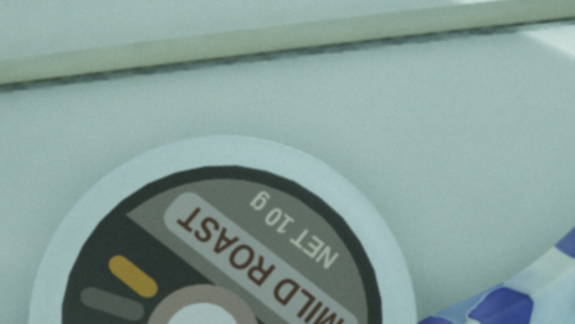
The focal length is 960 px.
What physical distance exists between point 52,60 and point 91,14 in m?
0.01

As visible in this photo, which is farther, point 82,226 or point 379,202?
point 379,202

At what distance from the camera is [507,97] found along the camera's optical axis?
0.19 metres

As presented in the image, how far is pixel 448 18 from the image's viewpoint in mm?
188

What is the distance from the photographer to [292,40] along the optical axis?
0.18 metres

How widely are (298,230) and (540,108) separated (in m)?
0.08

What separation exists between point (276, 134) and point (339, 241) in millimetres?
57

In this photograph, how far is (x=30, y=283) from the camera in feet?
0.57

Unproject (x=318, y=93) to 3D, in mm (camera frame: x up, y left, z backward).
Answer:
(13, -6, -185)

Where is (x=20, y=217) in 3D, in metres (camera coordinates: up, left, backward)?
(-0.010, 0.050, -0.176)

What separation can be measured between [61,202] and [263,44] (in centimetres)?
4.9

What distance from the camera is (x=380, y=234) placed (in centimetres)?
13.0

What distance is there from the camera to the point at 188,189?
13.0 centimetres

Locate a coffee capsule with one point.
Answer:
(225, 302)

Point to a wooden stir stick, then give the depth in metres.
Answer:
(504,9), 0.189 metres

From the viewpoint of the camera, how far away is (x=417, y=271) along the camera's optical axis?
0.18 meters

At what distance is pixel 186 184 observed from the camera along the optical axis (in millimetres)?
131

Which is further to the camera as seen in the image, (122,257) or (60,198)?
(60,198)

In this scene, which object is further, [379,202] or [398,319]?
[379,202]
